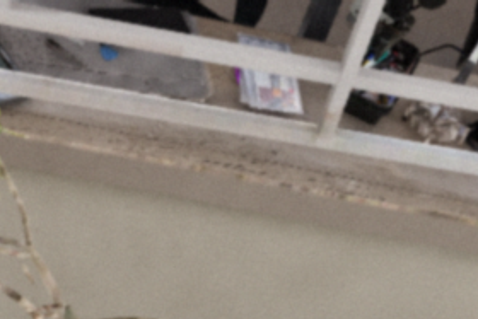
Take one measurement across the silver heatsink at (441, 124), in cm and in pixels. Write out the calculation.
Real span ≈ 11.3 cm
Edge pixels: (402, 117), (469, 130)
Apparent span = √((469 − 402)² + (130 − 117)²) = 68 px
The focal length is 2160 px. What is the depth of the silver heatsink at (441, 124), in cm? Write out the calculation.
Distance from the camera = focal length × real span ÷ apparent span = 2160 × 11.3 ÷ 68 = 358.9 cm
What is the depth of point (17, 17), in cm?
306.6
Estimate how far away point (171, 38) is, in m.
3.130
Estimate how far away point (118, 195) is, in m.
3.423
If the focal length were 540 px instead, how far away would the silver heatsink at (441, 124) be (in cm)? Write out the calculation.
Distance from the camera = focal length × real span ÷ apparent span = 540 × 11.3 ÷ 68 = 89.7 cm
